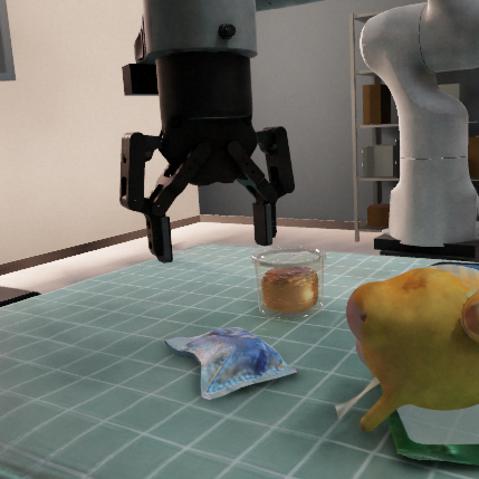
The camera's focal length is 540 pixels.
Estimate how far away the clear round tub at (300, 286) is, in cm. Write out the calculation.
Real span ≈ 7.4 cm
Edge pixels: (258, 293), (323, 289)
Apparent span = √((323 - 258)² + (293 - 289)²) = 65 px
Distance = focal length × real span / apparent span = 540 × 7.4 / 65 = 61.5 cm
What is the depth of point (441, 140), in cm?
85.3
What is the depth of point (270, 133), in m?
0.476
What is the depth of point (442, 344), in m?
0.334
